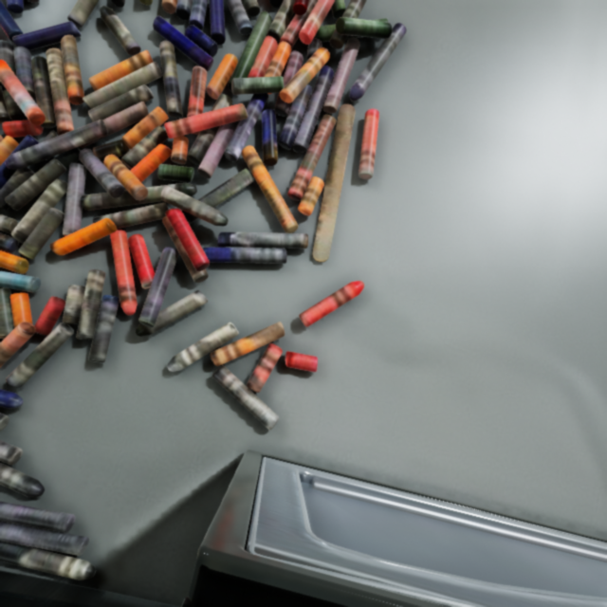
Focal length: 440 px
Prompt: Quick one: depth of the wooden stick near [340, 147] (inches)?
Response: 9.9 inches.

Prompt: What's the distance from my viewpoint to the blue crayon near [184, 42] (inches)?
Response: 9.8 inches.

Prompt: How distant is the pale violet crayon near [69, 217] from the grey crayon near [75, 297] (inches)?
Response: 1.7 inches.

Prompt: Give the depth of the pale violet crayon near [69, 217] relative to the camera. Use inches.
Response: 9.1 inches.

Prompt: Which has the larger depth value, the surface at [325, 602] or the surface at [173, 453]?
Response: The surface at [173, 453].

Prompt: how far away is the red crayon near [142, 266] from the camera in this shot
Use inches.
Response: 9.1 inches.

Prompt: How far back from the lens is the surface at [66, 376] (inches)?
Response: 9.0 inches.

Prompt: Please compute the straight-line distance between the red crayon near [142, 266] and the blue crayon near [184, 42]. Use inches.
Response: 5.1 inches.

